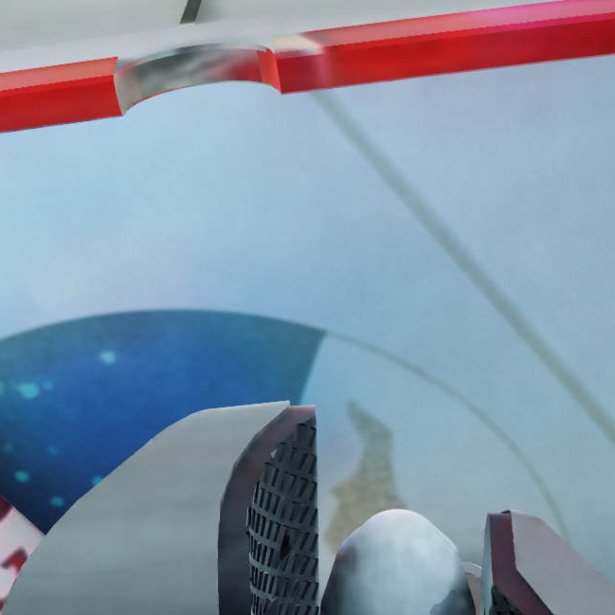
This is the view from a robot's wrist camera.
[request] which of the spot at <591, 609> and the spot at <82, 36> does the camera see from farther away
[reply] the spot at <82, 36>
[request] which of the spot at <128, 100> and the spot at <466, 586> does the camera see from farther away
[reply] the spot at <128, 100>
[request] which of the spot at <292, 599> and the spot at <27, 73> does the camera see from farther away
[reply] the spot at <27, 73>
[request] How much distance lies between the spot at <82, 36> and the spot at <591, 609>, point to point? I need it in mm.
[reply] about 112 mm
[request] Where along the depth axis is the spot at <371, 605>, counting from the camera? I need it in mm.
[reply] about 116 mm
